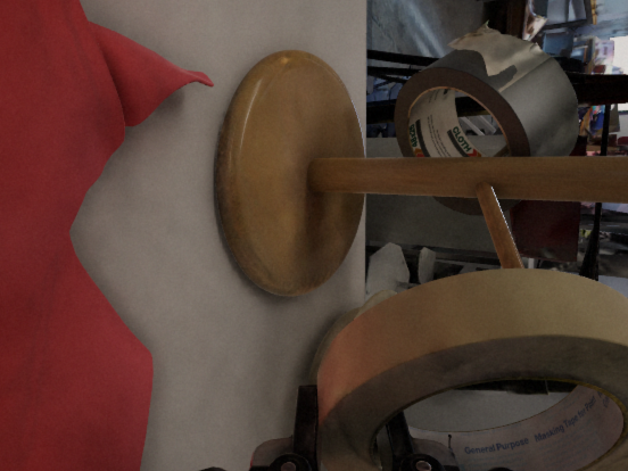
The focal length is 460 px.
### Determine whether the cream tape roll located at [453, 331] or the grey tape roll located at [544, 92] is closer to the camera.
the cream tape roll

### Which is nearer to the camera, would you say: the surface at [170, 43] or the wooden mug tree located at [294, 140]?
the surface at [170, 43]

### What depth does the camera see the surface at [57, 321] at?
~17.3 centimeters

### I need the actual distance from the surface at [495, 230] to the wooden mug tree located at [294, 140], not the on-screen one.
~13.7 centimeters

### How far into the scene is the surface at [14, 435], counting from the camera?
~16.8 centimeters

### Tell me the distance between the camera and the surface at [133, 321].
~21.7 centimeters

### Check which of the surface at [154, 34] and the surface at [29, 435] is farther from the camera.
the surface at [154, 34]

